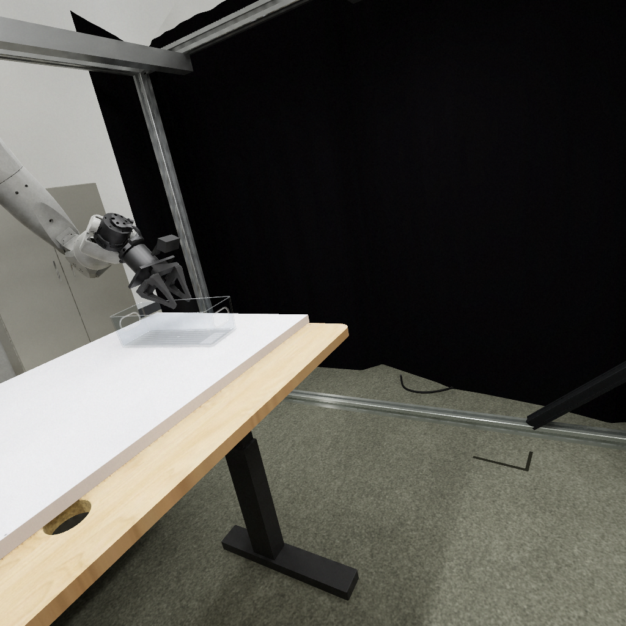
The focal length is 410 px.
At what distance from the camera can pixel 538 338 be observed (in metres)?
1.446

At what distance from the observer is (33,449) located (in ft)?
1.799

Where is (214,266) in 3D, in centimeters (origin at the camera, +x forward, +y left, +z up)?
(229.0, 55.5, 26.3)

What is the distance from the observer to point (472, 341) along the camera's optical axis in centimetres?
160.5

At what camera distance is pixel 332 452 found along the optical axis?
4.867 feet

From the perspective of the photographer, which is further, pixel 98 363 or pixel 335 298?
pixel 335 298

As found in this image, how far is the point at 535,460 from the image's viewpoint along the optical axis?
50.16 inches

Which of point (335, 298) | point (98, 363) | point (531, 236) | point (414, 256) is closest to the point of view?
point (98, 363)

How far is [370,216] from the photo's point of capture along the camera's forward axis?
5.887 feet

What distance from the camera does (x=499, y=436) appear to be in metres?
1.403

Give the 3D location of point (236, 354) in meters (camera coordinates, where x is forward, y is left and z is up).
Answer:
(0.736, 0.138, -0.075)

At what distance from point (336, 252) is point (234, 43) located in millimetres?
987

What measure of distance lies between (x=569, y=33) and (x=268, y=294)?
1.560m

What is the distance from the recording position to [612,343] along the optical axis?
50.38 inches

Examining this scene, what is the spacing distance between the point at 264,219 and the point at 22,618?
71.10 inches

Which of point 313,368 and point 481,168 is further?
point 481,168

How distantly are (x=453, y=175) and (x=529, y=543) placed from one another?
1.130 metres

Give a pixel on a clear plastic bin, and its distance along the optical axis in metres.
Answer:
[211, 312], 0.788 metres
